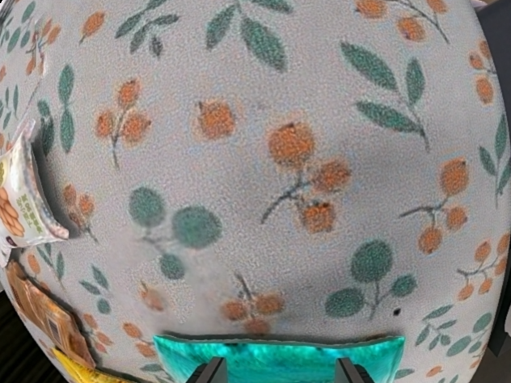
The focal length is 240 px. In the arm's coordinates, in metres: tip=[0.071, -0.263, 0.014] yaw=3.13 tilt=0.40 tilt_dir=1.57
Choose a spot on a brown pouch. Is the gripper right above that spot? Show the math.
Brown pouch: pixel (58, 331)
Going straight down, the gripper lands at: (281, 311)
Gap right in the picture ≈ -0.246 m
Gap up in the picture ≈ -0.051 m
Picture right, in the arm's axes = (cos(yaw), sin(yaw)) = (cos(3.13), sin(3.13)) = (-1.000, 0.012)
Picture up, in the arm's axes = (-sin(yaw), cos(yaw)) = (-0.012, -1.000)
Move = gap right * picture right + gap up * picture up = -0.246 * (-1.000, 0.012) + (-0.051) * (-0.012, -1.000) = (0.247, 0.048) m
Goal = tip + move = (0.071, -0.263) + (0.247, 0.048) = (0.318, -0.215) m
Distance to move = sqrt(0.247^2 + 0.048^2) = 0.252 m
Lined up (within 0.02 m)? 0.252 >= 0.02, so no
